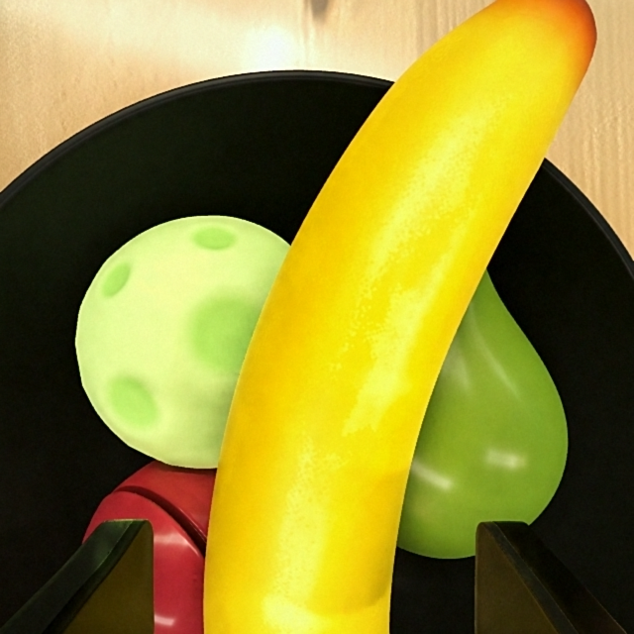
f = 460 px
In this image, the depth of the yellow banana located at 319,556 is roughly 68 mm.
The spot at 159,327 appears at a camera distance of 91 mm.
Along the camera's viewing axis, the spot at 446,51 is 74 mm out.
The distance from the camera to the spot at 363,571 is 72 mm.
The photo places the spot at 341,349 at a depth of 67 mm.
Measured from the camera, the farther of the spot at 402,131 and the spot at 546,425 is the spot at 546,425.
